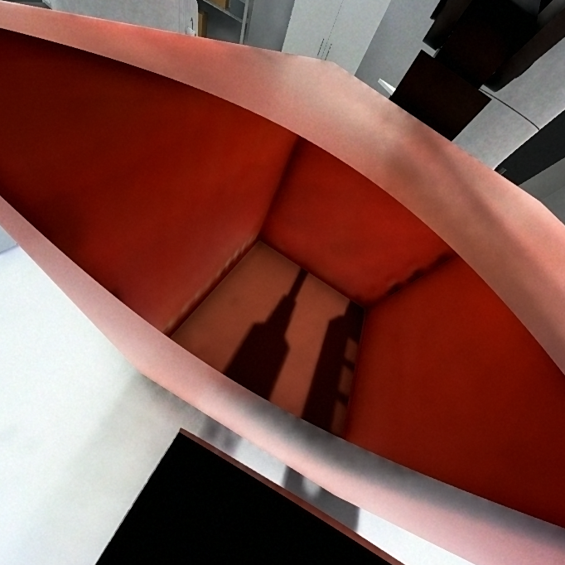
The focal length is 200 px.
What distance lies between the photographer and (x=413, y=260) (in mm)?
79

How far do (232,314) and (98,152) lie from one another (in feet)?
0.205

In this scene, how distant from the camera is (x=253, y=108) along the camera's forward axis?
0.014 metres

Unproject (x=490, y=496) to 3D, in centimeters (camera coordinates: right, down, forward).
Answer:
(3.4, 3.5, 3.4)

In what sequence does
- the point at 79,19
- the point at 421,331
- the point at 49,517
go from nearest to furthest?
the point at 79,19, the point at 49,517, the point at 421,331

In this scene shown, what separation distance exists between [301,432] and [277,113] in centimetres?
2.7

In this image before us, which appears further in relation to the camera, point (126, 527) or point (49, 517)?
point (49, 517)

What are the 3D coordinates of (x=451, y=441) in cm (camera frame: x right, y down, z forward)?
(3.5, 3.3, 4.2)

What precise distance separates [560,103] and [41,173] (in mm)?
458

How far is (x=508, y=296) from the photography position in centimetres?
1.3

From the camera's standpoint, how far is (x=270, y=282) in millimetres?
91

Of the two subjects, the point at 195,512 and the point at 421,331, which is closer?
the point at 195,512

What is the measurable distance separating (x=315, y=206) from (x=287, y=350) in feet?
0.188

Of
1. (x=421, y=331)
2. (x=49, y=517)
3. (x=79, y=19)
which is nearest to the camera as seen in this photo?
(x=79, y=19)

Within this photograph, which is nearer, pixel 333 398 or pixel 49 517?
pixel 49 517

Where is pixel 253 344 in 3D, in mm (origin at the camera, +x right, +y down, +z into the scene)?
(-11, 22, 73)

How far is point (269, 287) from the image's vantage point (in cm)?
8.9

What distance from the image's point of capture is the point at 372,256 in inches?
3.35

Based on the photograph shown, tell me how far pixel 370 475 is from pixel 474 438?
3.8cm

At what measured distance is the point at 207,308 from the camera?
0.074 metres

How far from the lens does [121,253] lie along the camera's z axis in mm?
28

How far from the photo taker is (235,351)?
0.228 ft

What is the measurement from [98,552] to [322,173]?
0.109 meters
